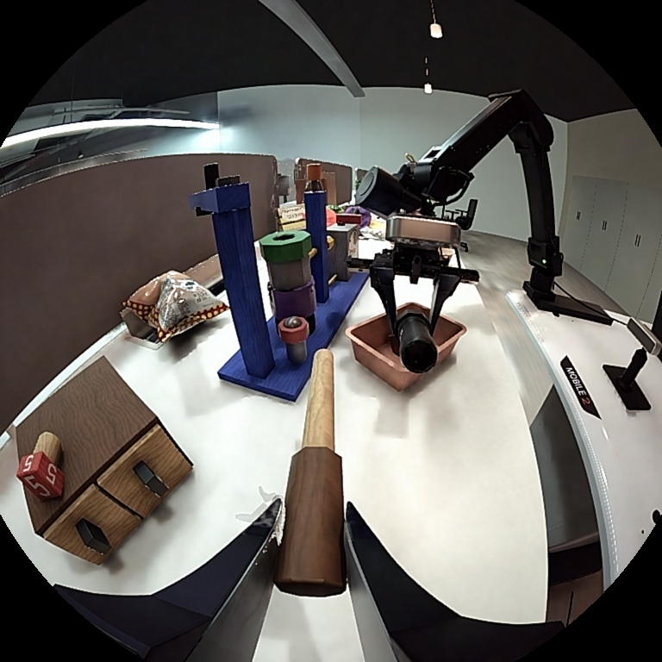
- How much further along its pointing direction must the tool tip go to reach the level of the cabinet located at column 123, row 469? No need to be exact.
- Approx. 5 cm.
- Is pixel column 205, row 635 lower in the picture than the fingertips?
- Yes.
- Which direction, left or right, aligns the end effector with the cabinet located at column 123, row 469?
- Left, no doubt.
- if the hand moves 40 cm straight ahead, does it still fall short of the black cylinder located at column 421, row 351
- No
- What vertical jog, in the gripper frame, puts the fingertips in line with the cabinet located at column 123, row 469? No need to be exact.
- Move the gripper 4 cm down.
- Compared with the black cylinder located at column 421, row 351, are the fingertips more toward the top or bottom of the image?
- The fingertips are closer to the bottom edge than the black cylinder located at column 421, row 351.
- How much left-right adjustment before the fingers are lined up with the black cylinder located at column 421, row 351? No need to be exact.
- About 10 cm right.
